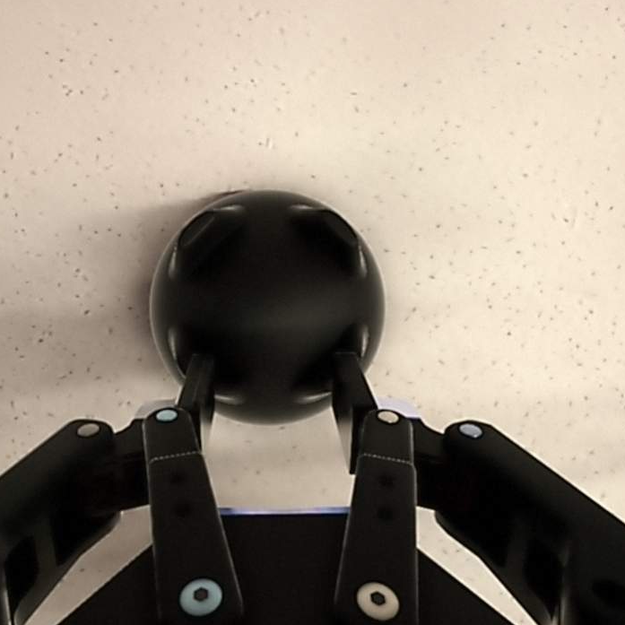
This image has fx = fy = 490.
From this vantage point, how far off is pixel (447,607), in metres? 0.083 metres.
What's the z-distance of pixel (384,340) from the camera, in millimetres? 264 millimetres.
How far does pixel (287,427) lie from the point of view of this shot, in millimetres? 258 millimetres.
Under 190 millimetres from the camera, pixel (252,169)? No.
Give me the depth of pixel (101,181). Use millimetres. 251 millimetres.
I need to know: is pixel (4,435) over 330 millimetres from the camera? No.
